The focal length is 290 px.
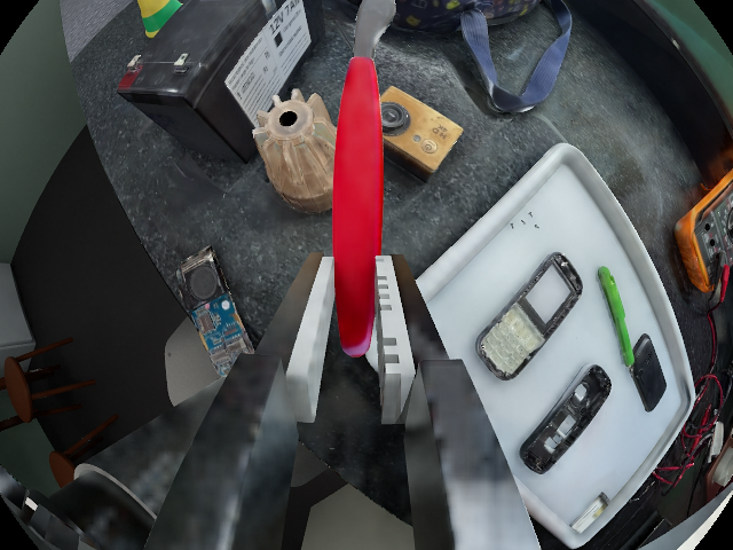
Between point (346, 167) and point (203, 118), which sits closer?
point (346, 167)

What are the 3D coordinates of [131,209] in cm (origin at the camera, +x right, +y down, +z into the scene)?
(-20.8, -5.8, 19.7)

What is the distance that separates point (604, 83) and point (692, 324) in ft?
1.03

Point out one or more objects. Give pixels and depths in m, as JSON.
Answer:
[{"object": "blue phone circuit board", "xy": [220, 307], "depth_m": 0.191}, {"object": "light brown holder", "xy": [300, 126], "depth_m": 0.120}, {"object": "dark patterned bag", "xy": [422, 12], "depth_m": 0.175}]

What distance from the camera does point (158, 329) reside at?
1.07 m

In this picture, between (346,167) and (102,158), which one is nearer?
(346,167)

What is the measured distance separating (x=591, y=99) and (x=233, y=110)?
1.106 ft

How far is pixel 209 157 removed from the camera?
0.654ft

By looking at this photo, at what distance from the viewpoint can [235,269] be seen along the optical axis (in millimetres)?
196

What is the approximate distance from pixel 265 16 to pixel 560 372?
329mm

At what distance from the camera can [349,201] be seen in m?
0.07

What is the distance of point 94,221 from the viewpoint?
1.08 m

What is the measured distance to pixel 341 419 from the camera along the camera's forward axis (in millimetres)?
193

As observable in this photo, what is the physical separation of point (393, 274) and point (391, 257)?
10 mm

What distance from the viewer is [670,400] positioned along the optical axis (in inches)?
7.59

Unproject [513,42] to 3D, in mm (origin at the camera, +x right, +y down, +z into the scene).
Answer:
(151, -238, 209)

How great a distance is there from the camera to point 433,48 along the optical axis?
20.6cm

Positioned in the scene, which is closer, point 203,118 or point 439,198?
point 203,118
